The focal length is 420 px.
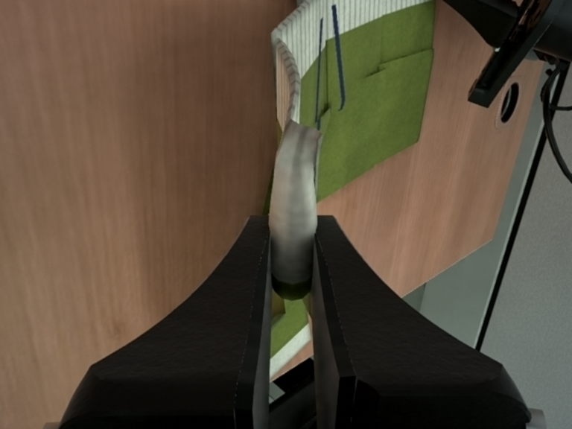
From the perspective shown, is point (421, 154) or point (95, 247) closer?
point (95, 247)

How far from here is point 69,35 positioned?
0.605 ft

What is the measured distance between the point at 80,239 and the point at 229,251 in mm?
152

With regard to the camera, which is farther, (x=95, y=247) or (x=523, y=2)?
(x=523, y=2)

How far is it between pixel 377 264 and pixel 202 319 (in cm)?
40.4

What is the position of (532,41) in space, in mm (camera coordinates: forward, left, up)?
(307, -180, 127)

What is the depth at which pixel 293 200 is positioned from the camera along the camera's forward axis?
0.104m

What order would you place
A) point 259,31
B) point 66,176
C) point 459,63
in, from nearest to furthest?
point 66,176 → point 259,31 → point 459,63

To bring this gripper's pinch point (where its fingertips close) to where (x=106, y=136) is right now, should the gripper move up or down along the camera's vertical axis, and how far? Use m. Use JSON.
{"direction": "up", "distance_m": 0.046}

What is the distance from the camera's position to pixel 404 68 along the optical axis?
0.344m

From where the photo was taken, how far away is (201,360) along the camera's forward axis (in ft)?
0.198

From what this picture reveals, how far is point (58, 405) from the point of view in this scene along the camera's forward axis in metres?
0.242

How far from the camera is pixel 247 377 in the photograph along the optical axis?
0.184ft

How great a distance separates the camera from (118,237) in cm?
23.3

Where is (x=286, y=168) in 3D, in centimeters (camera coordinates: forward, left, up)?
(10.9, 0.0, 1.2)

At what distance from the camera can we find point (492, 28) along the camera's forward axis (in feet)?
1.027

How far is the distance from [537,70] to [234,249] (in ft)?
2.166

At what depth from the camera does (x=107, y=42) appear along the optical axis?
196 mm

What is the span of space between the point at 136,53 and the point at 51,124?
53 mm

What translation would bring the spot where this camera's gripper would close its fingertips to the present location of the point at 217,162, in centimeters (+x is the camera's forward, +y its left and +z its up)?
(13.8, 4.4, 4.0)

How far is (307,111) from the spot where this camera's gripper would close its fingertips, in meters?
0.129

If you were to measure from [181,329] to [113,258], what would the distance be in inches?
7.19

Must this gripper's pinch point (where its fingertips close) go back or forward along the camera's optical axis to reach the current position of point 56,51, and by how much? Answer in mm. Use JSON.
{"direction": "forward", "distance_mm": 58}

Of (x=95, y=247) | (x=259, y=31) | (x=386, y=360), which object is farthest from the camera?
(x=259, y=31)

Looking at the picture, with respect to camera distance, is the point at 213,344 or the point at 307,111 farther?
the point at 307,111

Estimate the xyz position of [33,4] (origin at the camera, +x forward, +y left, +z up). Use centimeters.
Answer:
(17.2, 10.3, 8.6)

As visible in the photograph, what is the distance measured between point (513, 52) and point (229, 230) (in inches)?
10.18
